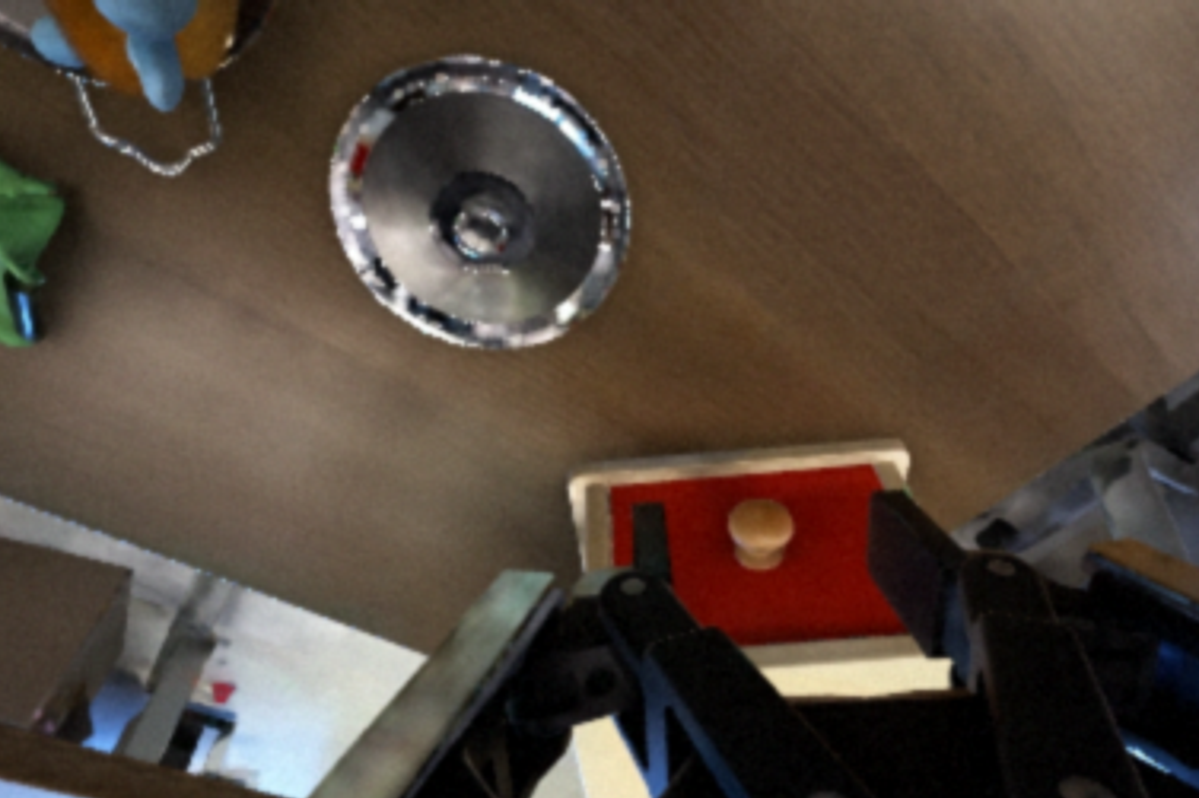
Prompt: Measured side to side, is the metal pot lid larger than 0.2 metres? (yes/no)
Response: No

Prompt: Depth to the metal pot lid, please. No need to be exact.
Response: 0.23 metres

